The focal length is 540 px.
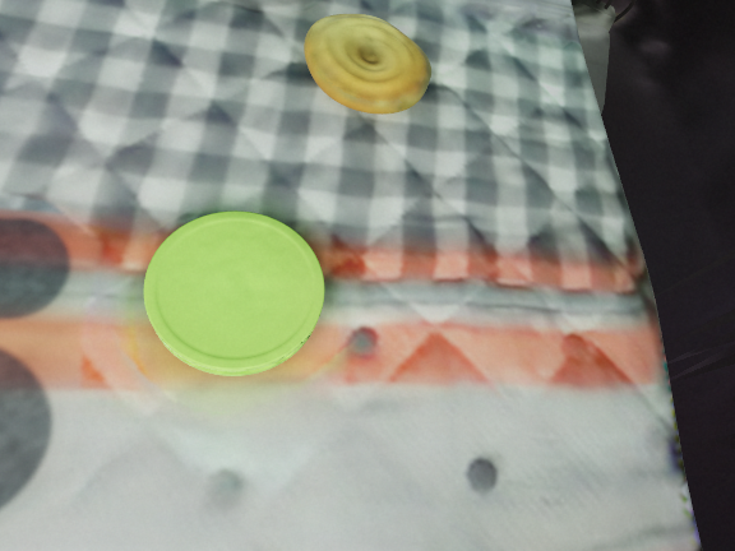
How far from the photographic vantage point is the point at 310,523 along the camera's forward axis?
0.421 ft

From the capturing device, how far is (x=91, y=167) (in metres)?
0.151

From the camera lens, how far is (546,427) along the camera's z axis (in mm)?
148

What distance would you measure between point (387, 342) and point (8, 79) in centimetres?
12.6

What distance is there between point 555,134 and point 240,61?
0.111m

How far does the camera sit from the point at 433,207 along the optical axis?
0.553ft

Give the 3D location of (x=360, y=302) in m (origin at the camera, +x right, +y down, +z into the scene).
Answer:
(-0.002, 0.008, 0.152)

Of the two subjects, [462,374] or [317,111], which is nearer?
[462,374]

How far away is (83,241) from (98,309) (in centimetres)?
1.9

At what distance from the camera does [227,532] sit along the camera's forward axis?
0.125 m

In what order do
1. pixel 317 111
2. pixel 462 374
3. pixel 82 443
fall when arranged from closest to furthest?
pixel 82 443 < pixel 462 374 < pixel 317 111

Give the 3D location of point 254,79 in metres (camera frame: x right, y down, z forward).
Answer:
(-0.035, -0.061, 0.173)

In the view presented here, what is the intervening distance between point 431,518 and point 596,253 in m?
0.100

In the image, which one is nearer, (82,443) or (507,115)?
(82,443)

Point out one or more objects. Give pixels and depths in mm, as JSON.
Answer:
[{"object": "golden round cookie", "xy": [361, 65], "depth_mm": 176}]

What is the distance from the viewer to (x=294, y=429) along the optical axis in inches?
5.35

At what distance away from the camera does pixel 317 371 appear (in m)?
0.143

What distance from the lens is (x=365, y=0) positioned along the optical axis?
0.196m
